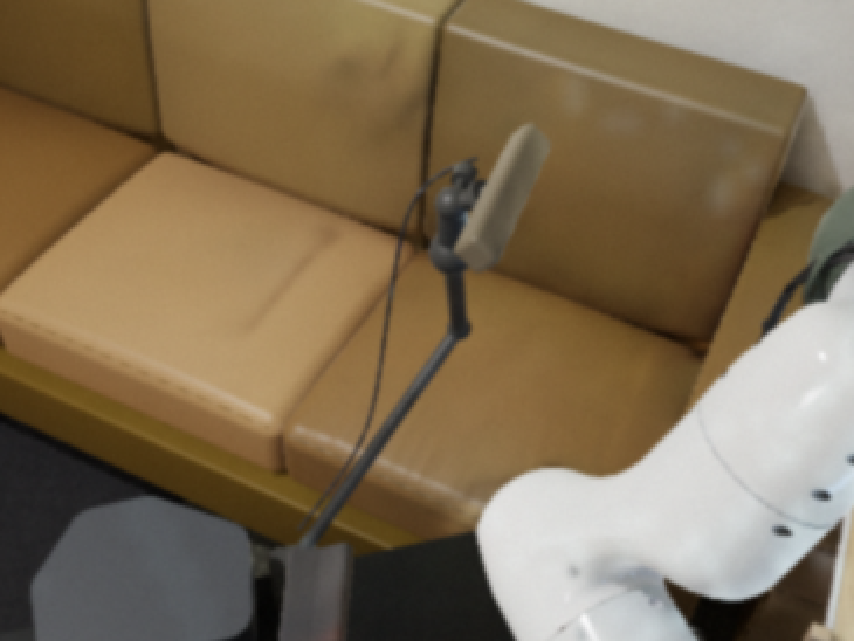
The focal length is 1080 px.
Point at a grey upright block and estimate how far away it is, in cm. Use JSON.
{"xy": [319, 632], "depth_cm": 87.5}
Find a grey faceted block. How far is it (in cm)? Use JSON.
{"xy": [183, 618], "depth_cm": 106.0}
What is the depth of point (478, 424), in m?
1.722
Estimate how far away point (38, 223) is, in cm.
198.6
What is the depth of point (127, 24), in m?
2.022
